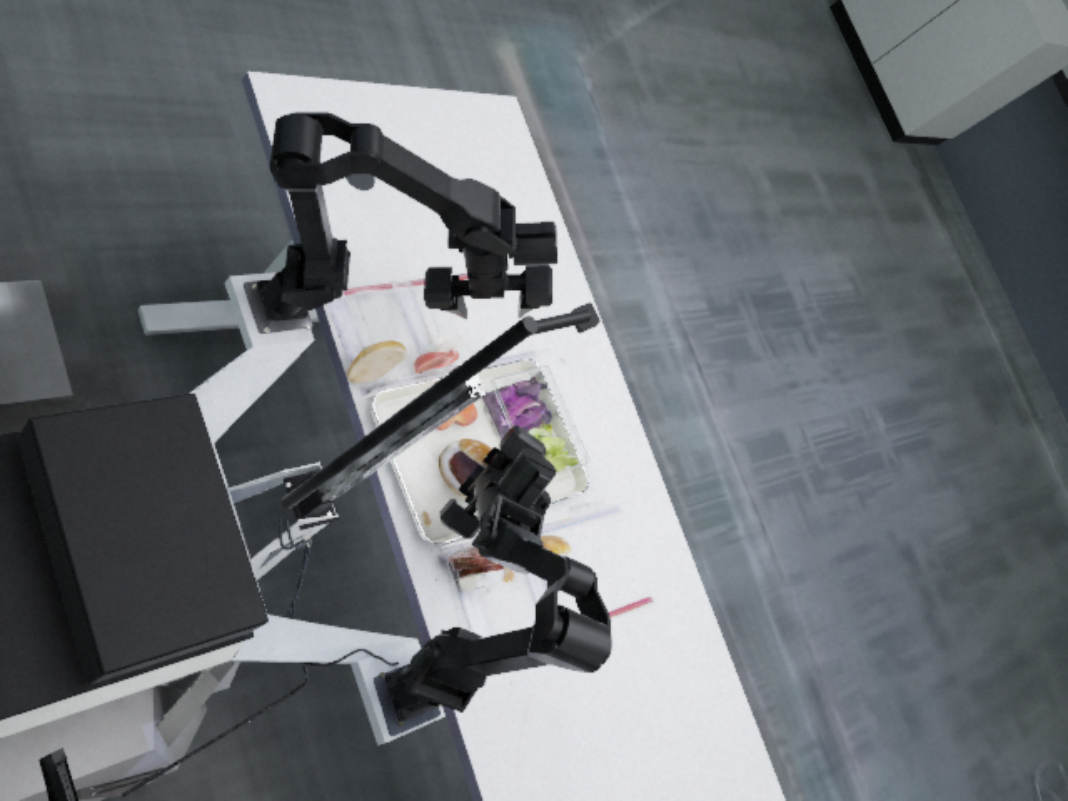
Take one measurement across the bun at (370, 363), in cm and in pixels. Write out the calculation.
Real size ≈ 9.6 cm
Edge pixels: (347, 375), (403, 347)
Size in pixels = sqrt((403 - 347)^2 + (375 - 347)^2) = 63 px
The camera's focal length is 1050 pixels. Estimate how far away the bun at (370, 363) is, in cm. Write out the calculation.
Depth = focal length * real size / size in pixels = 1050 * 9.6 / 63 = 160.0 cm
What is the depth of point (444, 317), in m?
1.802
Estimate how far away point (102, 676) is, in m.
1.158
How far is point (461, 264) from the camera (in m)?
1.873
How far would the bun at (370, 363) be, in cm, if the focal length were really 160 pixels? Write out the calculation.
Depth = focal length * real size / size in pixels = 160 * 9.6 / 63 = 24.4 cm
